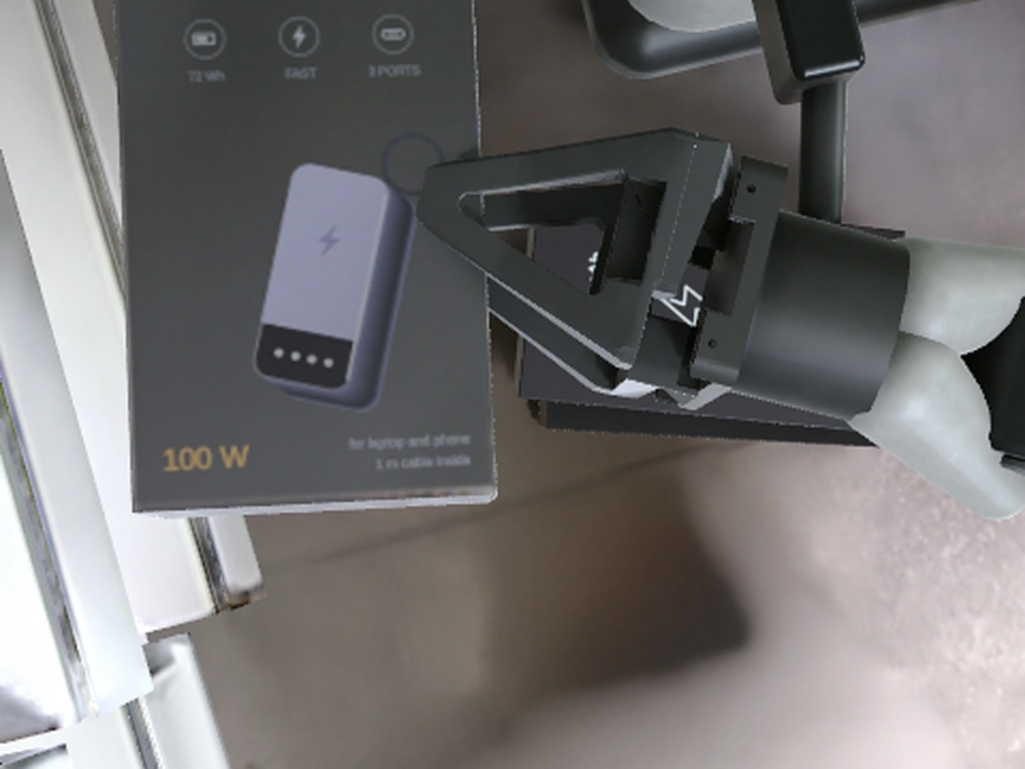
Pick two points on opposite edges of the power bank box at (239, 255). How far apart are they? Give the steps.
Real size: about 9.0 cm
Opposite edges: (124, 260), (452, 248)
Size in the image = sqrt((452 - 124)^2 + (260 - 248)^2) = 328 px
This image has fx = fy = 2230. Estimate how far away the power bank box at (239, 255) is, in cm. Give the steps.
Depth = focal length * real size / size in the image = 2230 * 9.0 / 328 = 61.2 cm
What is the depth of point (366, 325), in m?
0.62
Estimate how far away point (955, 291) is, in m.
0.66
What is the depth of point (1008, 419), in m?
0.68
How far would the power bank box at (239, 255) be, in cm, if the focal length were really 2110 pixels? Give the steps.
Depth = focal length * real size / size in the image = 2110 * 9.0 / 328 = 57.9 cm
